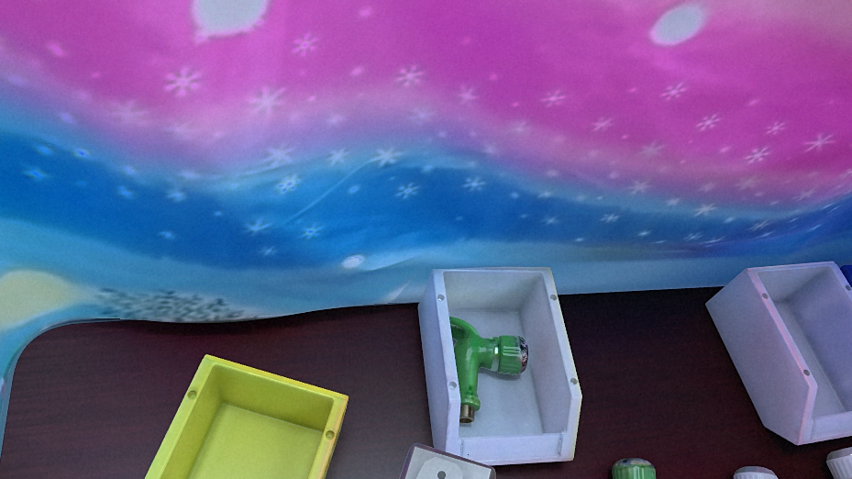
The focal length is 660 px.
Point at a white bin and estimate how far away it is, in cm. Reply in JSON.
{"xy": [791, 330], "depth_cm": 77.3}
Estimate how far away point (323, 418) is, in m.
0.57
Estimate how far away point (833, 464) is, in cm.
66.3
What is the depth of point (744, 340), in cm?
71.4
